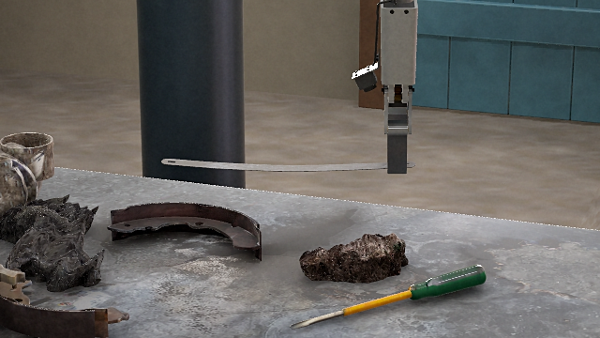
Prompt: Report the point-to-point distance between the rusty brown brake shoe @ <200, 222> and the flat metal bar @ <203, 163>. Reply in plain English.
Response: Somewhere around 0.08m.

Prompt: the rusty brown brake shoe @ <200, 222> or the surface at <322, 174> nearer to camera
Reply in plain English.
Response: The rusty brown brake shoe @ <200, 222> is nearer the lens.

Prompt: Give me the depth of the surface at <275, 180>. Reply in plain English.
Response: The surface at <275, 180> sits about 3.75m away.

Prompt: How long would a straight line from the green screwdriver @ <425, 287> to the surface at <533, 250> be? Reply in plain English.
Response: 0.21m

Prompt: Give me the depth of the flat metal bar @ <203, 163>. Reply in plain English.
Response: Roughly 1.94m.

